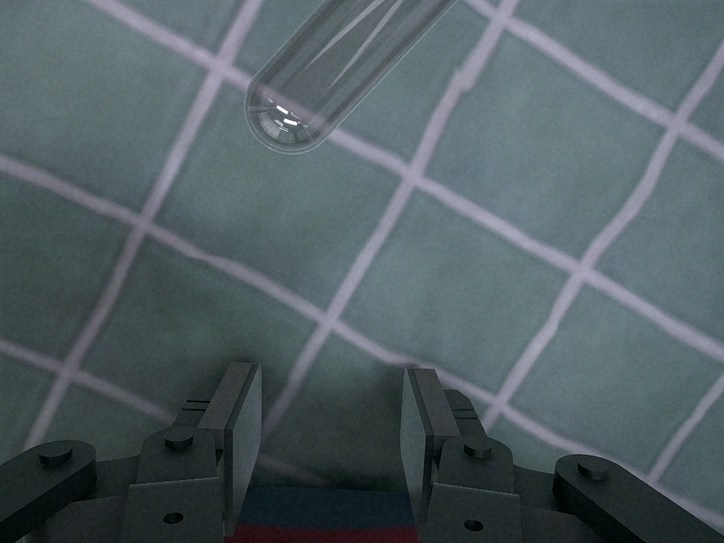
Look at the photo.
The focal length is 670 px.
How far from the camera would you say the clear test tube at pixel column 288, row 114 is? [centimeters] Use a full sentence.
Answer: From the viewpoint of this photo, the clear test tube at pixel column 288, row 114 is 12.8 centimeters away.
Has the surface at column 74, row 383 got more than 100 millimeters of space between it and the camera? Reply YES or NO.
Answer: YES.
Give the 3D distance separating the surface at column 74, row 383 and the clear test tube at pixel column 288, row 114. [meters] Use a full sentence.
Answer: Going straight from the surface at column 74, row 383 to the clear test tube at pixel column 288, row 114 covers 0.084 meters.
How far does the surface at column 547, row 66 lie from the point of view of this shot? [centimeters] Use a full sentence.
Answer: The estimated depth of the surface at column 547, row 66 from the camera is 14.9 centimeters.
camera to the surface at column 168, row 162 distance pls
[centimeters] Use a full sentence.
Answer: The surface at column 168, row 162 lies at roughly 14.8 centimeters from the camera.
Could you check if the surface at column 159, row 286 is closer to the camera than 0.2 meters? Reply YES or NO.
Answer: YES.
